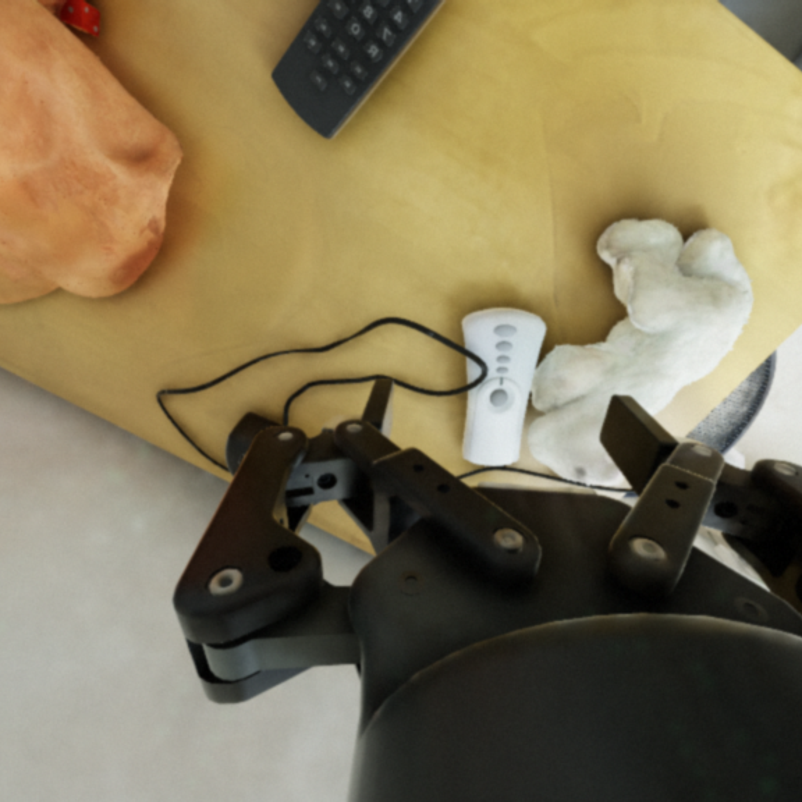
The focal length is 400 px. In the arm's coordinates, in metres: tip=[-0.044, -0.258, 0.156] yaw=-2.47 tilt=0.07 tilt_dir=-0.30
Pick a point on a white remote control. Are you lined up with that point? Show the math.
White remote control: pixel (494, 339)
Spot straight below the gripper: (475, 326)
Gap right in the picture: about 0.014 m
Gap up in the picture: about -0.008 m
Picture right, in the arm's axes = (cos(yaw), sin(yaw)) = (cos(-2.47), sin(-2.47)) = (-0.783, -0.622)
Picture up, in the arm's axes = (-sin(yaw), cos(yaw)) = (0.622, -0.783)
Move = gap right * picture right + gap up * picture up = 0.014 * (-0.783, -0.622) + (-0.008) * (0.622, -0.783) = (-0.016, -0.002) m
Goal = tip + move = (-0.044, -0.258) + (-0.016, -0.002) = (-0.060, -0.260) m
Length of the move = sqrt((-0.016)^2 + (-0.002)^2) = 0.016 m
Lined up (within 0.02 m)? 0.016 < 0.02, so yes
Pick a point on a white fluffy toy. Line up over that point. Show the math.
White fluffy toy: pixel (703, 316)
Spot straight below the gripper: (475, 326)
Gap right in the picture: about 0.122 m
Gap up in the picture: about 0.026 m
Picture right, in the arm's axes = (cos(yaw), sin(yaw)) = (cos(-2.47), sin(-2.47)) = (-0.783, -0.622)
Picture up, in the arm's axes = (-sin(yaw), cos(yaw)) = (0.622, -0.783)
Move = gap right * picture right + gap up * picture up = 0.122 * (-0.783, -0.622) + 0.026 * (0.622, -0.783) = (-0.079, -0.096) m
Goal = tip + move = (-0.044, -0.258) + (-0.079, -0.096) = (-0.123, -0.354) m
Length of the move = sqrt((-0.079)^2 + (-0.096)^2) = 0.124 m
Lined up before the move (within 0.02 m)? 0.124 >= 0.02, so no
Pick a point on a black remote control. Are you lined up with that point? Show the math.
Black remote control: pixel (361, 35)
Spot straight below the gripper: (475, 326)
Gap right in the picture: about -0.084 m
Gap up in the picture: about 0.164 m
Picture right, in the arm's axes = (cos(yaw), sin(yaw)) = (cos(-2.47), sin(-2.47)) = (-0.783, -0.622)
Picture up, in the arm's axes = (-sin(yaw), cos(yaw)) = (0.622, -0.783)
Move = gap right * picture right + gap up * picture up = -0.084 * (-0.783, -0.622) + 0.164 * (0.622, -0.783) = (0.168, -0.076) m
Goal = tip + move = (-0.044, -0.258) + (0.168, -0.076) = (0.124, -0.334) m
Length of the move = sqrt(0.168^2 + (-0.076)^2) = 0.184 m
Lined up (within 0.02 m)? 0.184 >= 0.02, so no
